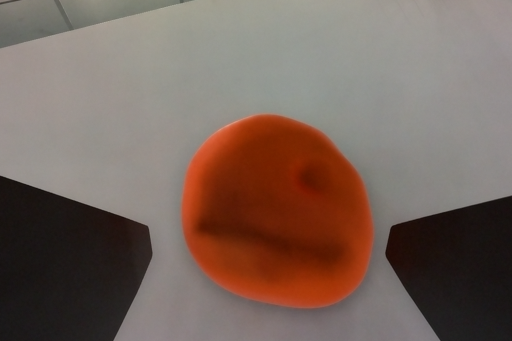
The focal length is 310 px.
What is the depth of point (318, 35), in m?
0.244
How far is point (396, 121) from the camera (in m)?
0.189
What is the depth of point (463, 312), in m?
0.064
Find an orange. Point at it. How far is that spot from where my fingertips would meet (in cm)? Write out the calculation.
Where the fingertips would meet: at (269, 239), depth ≈ 9.6 cm
Orange: at (273, 248), depth ≈ 8.7 cm
Forward = object depth - fingertip depth = 8.7 - 9.6 = -0.9 cm
Right of the fingertips ≈ 0.1 cm
Down from the fingertips ≈ 0.0 cm
Total distance = √(forward² + right² + down²) = √((-0.9)² + 0.1² + 0.0²) = 0.9 cm
